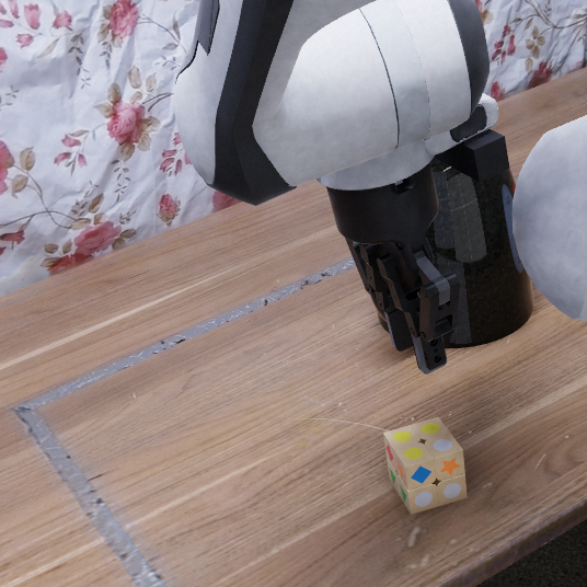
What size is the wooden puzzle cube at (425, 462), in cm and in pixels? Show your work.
Real size ≈ 6.8 cm
Endpoints: (414, 424), (438, 505)
Size in the image = √((438 − 414)² + (505 − 424)²) = 84 px
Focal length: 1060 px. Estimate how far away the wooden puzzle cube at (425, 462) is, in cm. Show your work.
Distance = focal length × real size / size in the image = 1060 × 6.8 / 84 = 85.8 cm
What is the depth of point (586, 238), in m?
0.471
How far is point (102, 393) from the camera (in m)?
1.093
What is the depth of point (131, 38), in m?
1.290
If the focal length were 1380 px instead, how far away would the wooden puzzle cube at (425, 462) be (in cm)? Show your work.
Distance = focal length × real size / size in the image = 1380 × 6.8 / 84 = 111.7 cm
